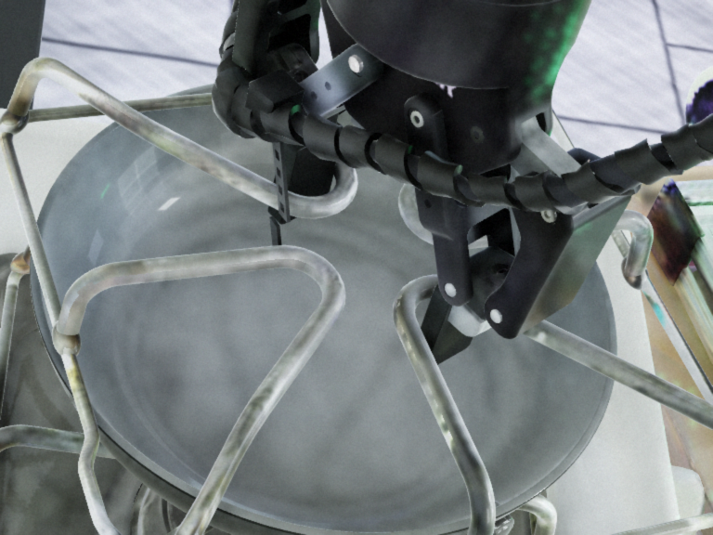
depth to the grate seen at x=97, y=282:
20.7 inches.
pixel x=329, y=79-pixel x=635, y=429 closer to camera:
Pixel x=329, y=79.
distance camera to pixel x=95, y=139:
24.2 inches.
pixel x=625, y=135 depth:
87.2 inches.
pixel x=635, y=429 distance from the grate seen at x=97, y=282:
9.8 inches.
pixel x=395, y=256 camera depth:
26.4 inches.
